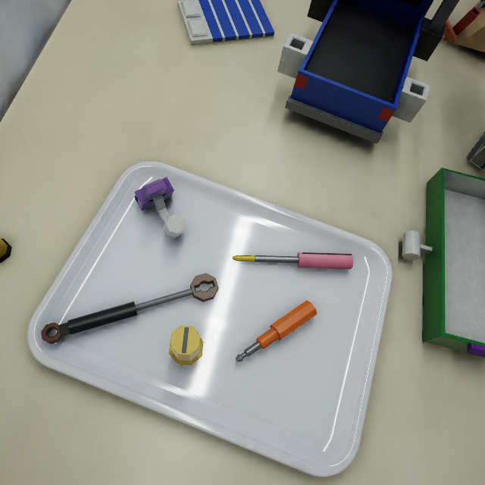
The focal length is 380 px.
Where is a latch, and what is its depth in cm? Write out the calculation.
Position in the image: (158, 186)
Endpoints: (149, 183), (175, 237)
Span in the image = √((175 − 149)² + (237 − 183)²) = 60 px
Actual span ≈ 4.9 cm
Depth = focal length × actual span / span in the image = 380 × 4.9 / 60 = 31.0 cm
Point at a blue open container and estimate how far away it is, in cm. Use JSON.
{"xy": [364, 49], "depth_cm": 40.6}
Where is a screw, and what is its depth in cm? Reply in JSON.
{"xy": [180, 345], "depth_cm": 24.7}
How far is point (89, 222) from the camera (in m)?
0.337
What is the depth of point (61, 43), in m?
0.424
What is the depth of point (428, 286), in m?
0.337
